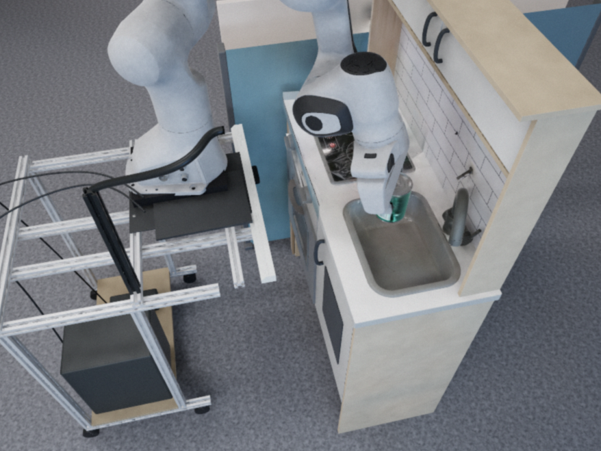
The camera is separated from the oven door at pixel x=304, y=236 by one thousand four hundred fourteen millimetres.
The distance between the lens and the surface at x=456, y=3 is seven hundred sixty-five millimetres.
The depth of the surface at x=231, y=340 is one thousand five hundred ninety-three millimetres.
